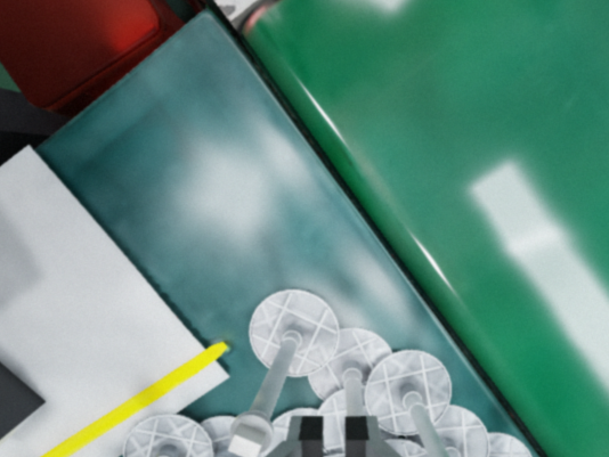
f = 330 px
Prompt: Which lies at a shorter distance from the camera: the gray stand at (290,341) or point (40,344)? Reply in plain English.
Response: Between the gray stand at (290,341) and point (40,344), the one more in the foreground is the gray stand at (290,341).

Prompt: Which lies at a shorter distance from the camera: point (591,210) or the long yellow tape strip at (189,367)? Reply in plain English.
Response: Between point (591,210) and the long yellow tape strip at (189,367), the one more in the foreground is point (591,210).

Prompt: Which lies at a shorter distance from the camera: point (538,162) or the white sheet at (5,259)? Reply in plain English.
Response: Between point (538,162) and the white sheet at (5,259), the one more in the foreground is point (538,162).

Prompt: Which lies at a shorter distance from the camera: point (116,269) or point (389,16)? Reply in plain English.
Response: Between point (116,269) and point (389,16), the one more in the foreground is point (389,16).

Prompt: How distant is the long yellow tape strip at (189,367) from point (389,16)? Reply in plain English.
Response: Taking depth into account, point (389,16) and the long yellow tape strip at (189,367) are 40.2 cm apart.

Prompt: What's the length of the vector from the white sheet at (5,259) to the gray stand at (290,341)? Reply in plain English.
Response: Straight-line distance, the white sheet at (5,259) to the gray stand at (290,341): 30.4 cm.

Prompt: I'm checking: point (340,212) further than 20 cm from the camera?
Response: Yes.

